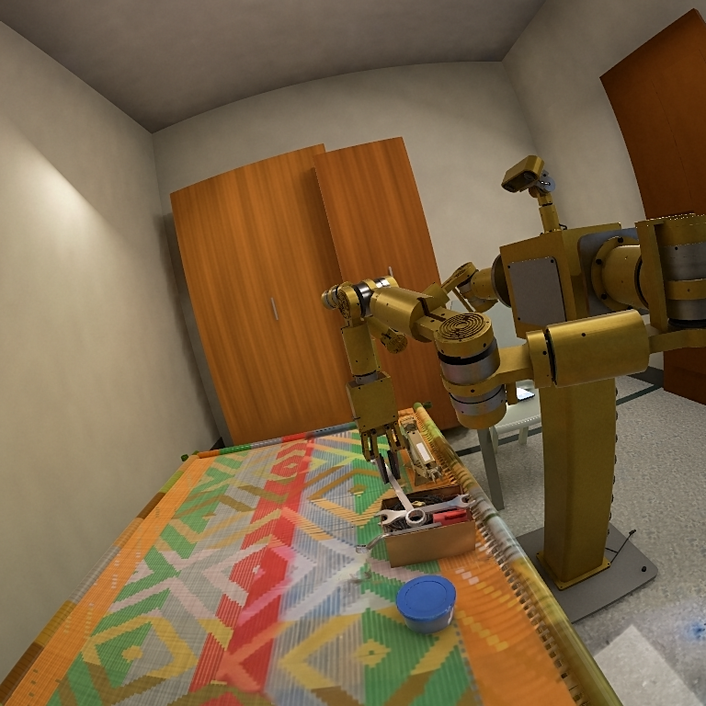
Between the long silver ring spanner located at <412, 510> and the blue lidded container located at <427, 628>, the one that lies farther from the camera is the long silver ring spanner.
From the camera's viewpoint, the farther of the open cardboard tool box located at <399, 555> and pixel <655, 483> is pixel <655, 483>.
The scene depth at pixel <226, 356> is 95.1 inches.
By my estimate, pixel <51, 211> is 49.9 inches from the camera.
The beige metal scissor jack located at <419, 448> has a depth from the camera of 36.4 inches.
Between pixel <670, 550> and pixel <454, 598>, the one more in the foreground is pixel <454, 598>.
The distance separating the beige metal scissor jack located at <419, 448> and the blue lidded container located at <427, 628> is roughly 19.9 inches.
The camera's distance to pixel <415, 588> comes out to 20.5 inches.
